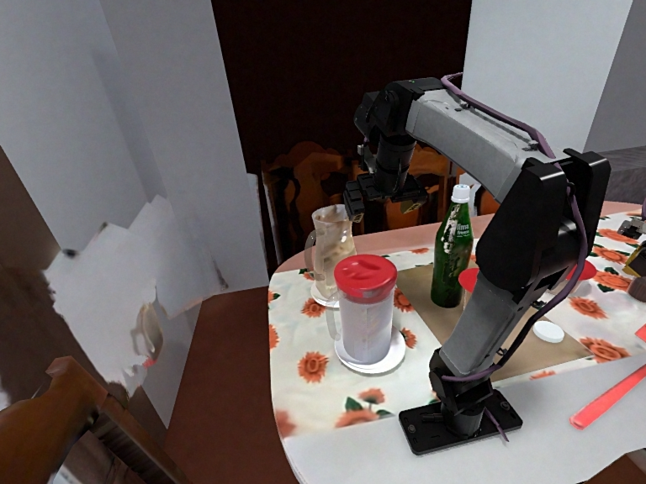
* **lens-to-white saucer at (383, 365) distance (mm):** 638
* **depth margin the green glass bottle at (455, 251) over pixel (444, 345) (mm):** 229
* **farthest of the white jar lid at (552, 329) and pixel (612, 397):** white jar lid at (552, 329)
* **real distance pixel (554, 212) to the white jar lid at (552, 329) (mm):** 570
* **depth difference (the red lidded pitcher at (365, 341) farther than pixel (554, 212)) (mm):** 351
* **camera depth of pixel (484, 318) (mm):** 370
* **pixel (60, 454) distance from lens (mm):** 386
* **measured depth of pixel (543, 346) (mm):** 653
